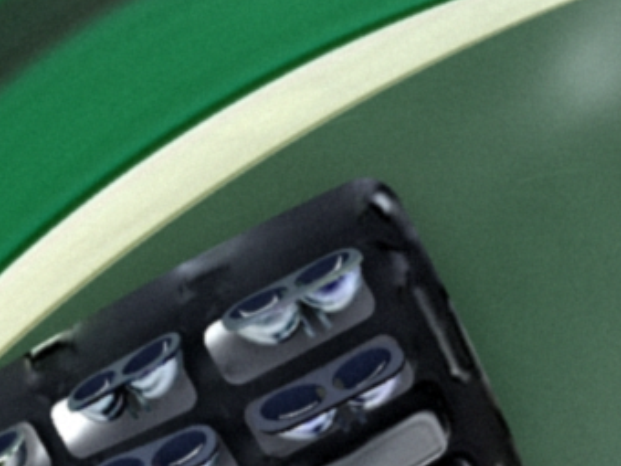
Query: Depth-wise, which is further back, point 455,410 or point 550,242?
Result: Point 550,242
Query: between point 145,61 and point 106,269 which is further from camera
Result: Point 145,61
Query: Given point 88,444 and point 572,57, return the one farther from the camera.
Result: Point 572,57
